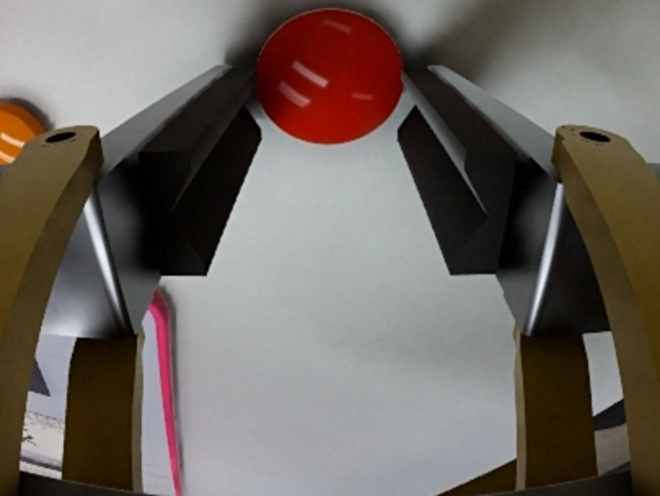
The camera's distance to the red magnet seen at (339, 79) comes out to 11 cm.
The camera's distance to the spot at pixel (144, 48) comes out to 12 cm.
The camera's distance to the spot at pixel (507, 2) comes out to 11 cm.
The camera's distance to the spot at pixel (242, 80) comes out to 10 cm.
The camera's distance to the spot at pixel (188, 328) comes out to 21 cm.
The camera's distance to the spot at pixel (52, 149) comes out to 5 cm.
